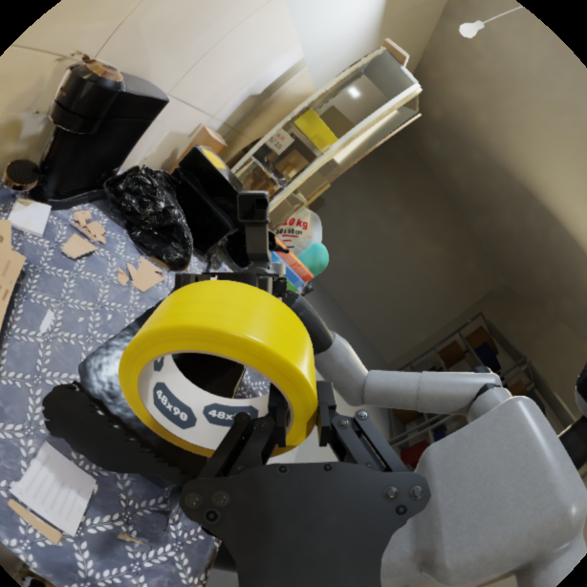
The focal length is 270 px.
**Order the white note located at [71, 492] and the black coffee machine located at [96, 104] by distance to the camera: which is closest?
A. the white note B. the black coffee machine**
A

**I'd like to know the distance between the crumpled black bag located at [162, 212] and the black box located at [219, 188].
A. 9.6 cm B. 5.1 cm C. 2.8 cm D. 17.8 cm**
D

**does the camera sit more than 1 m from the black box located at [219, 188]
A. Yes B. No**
B

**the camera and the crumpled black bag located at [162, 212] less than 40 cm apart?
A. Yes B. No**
B

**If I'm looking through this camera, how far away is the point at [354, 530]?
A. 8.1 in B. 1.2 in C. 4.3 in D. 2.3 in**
D

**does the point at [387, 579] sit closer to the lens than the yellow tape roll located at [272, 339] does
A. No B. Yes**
A

